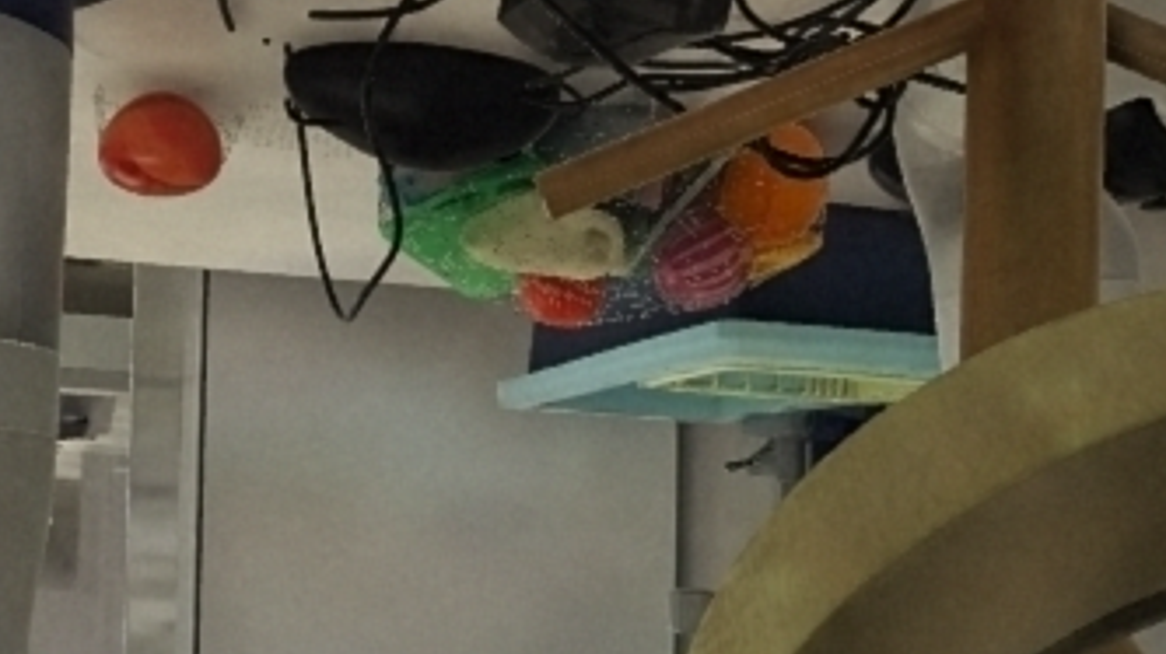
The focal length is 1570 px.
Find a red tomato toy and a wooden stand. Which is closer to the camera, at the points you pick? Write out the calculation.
Red tomato toy: pixel (141, 145), depth ≈ 75.4 cm
Wooden stand: pixel (1024, 201), depth ≈ 26.1 cm
Compare the depths: 26.1 < 75.4
Closer to the camera: wooden stand
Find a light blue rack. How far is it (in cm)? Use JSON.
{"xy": [677, 382], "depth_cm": 105.8}
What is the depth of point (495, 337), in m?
1.43
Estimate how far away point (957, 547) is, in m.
0.14
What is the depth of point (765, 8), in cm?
63.6
